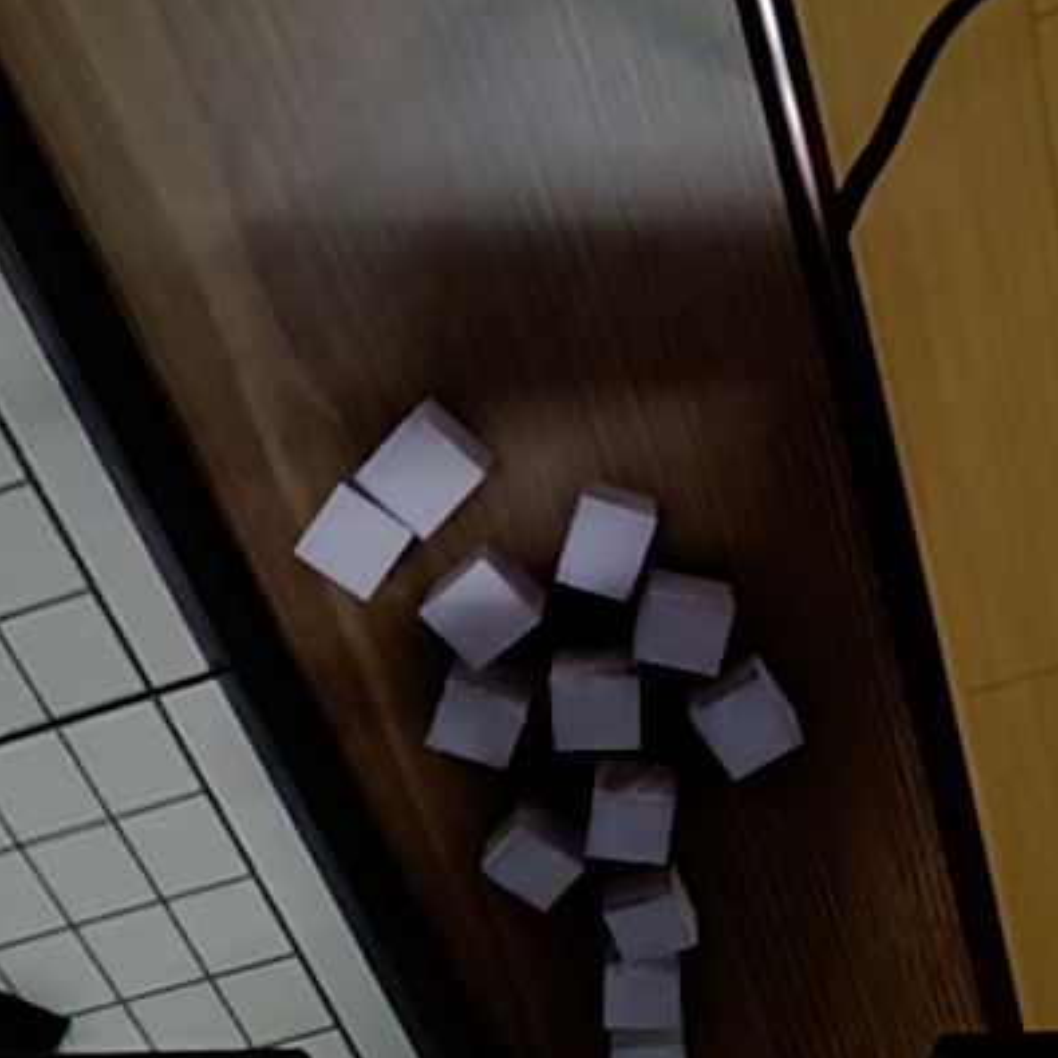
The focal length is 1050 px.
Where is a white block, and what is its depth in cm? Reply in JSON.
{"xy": [480, 609], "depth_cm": 13.4}
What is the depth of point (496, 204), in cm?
12.4
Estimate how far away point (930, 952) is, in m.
0.168
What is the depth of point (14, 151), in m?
0.117
